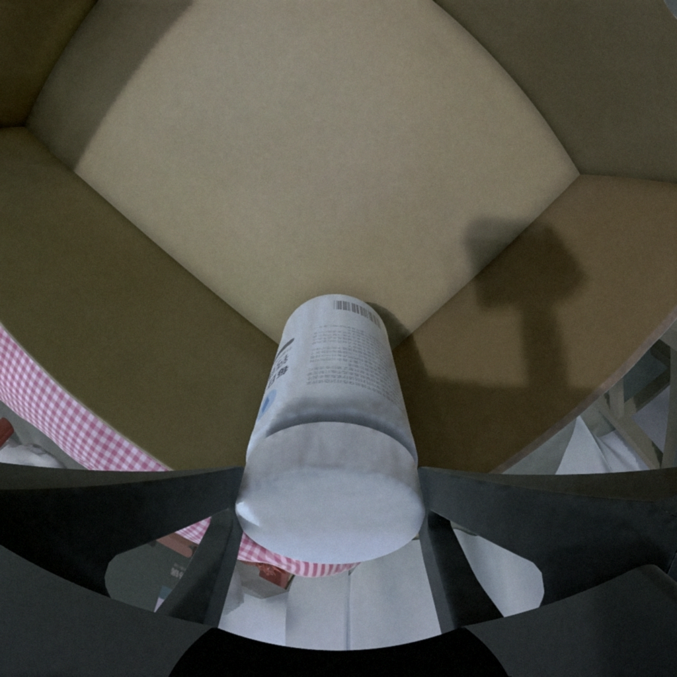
How far is the point at x=555, y=548 away from the point at x=129, y=160 in inches? Leave out the unit. Answer: 8.4
camera-to-point at x=235, y=277 minus camera-to-point at x=555, y=548 in inches? Leave out the unit. Answer: 5.7
How much is the distance from the point at x=256, y=203 to the point at x=402, y=131 in inches? Leave out the unit. Answer: 3.1
depth from camera for the point at x=129, y=160
(in inches) Leave out the unit. Answer: 5.6
